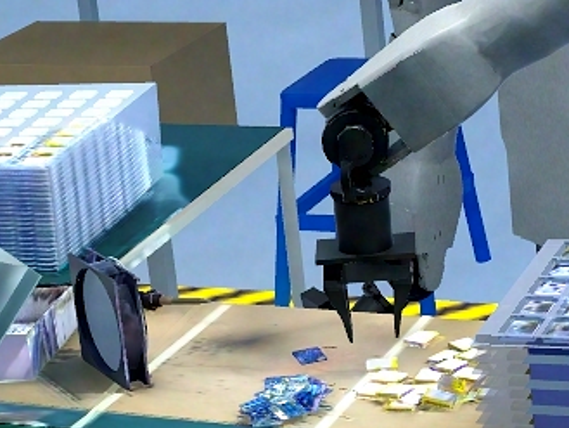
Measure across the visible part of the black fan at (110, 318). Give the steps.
Physical span ≈ 14.1 cm
Endpoints: (101, 255), (120, 386)
Span in pixels = sqrt((120 - 101)^2 + (386 - 255)^2) = 132 px
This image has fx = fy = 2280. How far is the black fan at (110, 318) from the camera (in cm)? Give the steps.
Distance = focal length * physical span / span in pixels = 2280 * 14.1 / 132 = 243.5 cm
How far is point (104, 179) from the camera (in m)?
2.960
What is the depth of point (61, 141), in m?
2.878
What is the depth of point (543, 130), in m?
2.746
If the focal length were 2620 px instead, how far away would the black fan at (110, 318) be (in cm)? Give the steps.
Distance = focal length * physical span / span in pixels = 2620 * 14.1 / 132 = 279.9 cm
